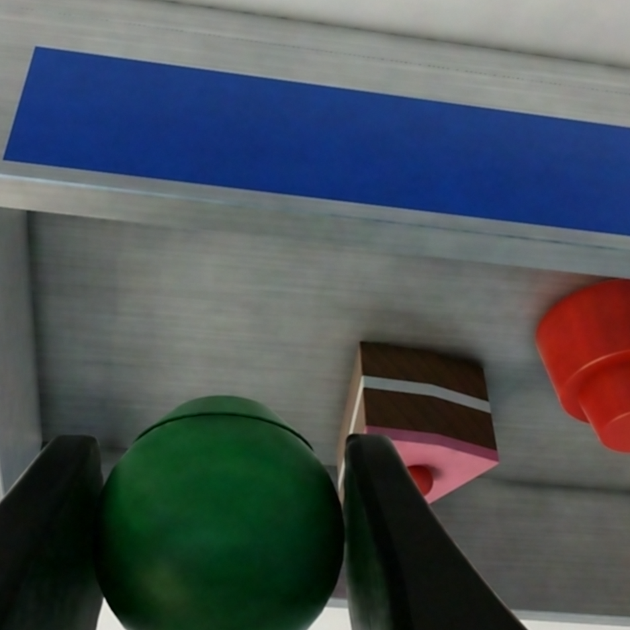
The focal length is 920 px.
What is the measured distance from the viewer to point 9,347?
0.173 metres

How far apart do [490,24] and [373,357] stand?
7.9 centimetres

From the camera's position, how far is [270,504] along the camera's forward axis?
0.362ft

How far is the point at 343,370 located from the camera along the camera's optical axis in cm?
21.9

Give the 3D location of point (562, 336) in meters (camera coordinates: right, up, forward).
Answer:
(0.053, -0.005, 0.198)

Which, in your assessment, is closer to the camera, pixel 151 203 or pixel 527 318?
pixel 151 203

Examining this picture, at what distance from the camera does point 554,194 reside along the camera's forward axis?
0.139m

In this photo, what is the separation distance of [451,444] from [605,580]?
8.1 centimetres

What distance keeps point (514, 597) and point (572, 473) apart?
41mm

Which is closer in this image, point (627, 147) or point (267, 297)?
point (627, 147)

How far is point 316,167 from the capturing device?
132 mm

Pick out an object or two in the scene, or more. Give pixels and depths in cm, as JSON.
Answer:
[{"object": "green ball", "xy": [256, 526], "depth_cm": 10.9}, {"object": "small red stepped cylinder", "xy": [592, 366], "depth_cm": 19.1}]

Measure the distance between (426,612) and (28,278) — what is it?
126 millimetres

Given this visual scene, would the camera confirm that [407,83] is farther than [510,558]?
No

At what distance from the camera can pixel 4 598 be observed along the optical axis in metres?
0.091

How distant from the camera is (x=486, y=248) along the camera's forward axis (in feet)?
0.435

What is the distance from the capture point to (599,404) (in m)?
0.191

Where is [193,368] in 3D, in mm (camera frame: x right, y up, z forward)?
(-29, -13, 217)
